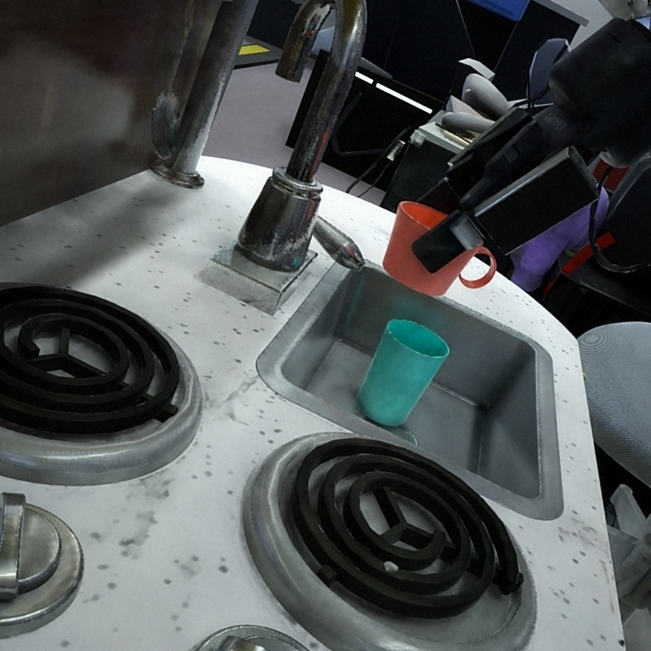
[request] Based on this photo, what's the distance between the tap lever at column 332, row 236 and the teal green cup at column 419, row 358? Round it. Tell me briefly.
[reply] Best guess: 0.11m.
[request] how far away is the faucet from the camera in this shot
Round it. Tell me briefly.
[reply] Looks like 0.45m.
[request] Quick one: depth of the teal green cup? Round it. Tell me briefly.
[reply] The depth is 0.52m.
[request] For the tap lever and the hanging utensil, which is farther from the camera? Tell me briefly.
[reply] The tap lever is more distant.
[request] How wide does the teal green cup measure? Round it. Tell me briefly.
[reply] Close to 0.04m.
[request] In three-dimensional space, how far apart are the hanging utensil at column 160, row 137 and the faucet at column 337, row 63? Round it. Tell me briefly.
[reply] It's about 0.11m.
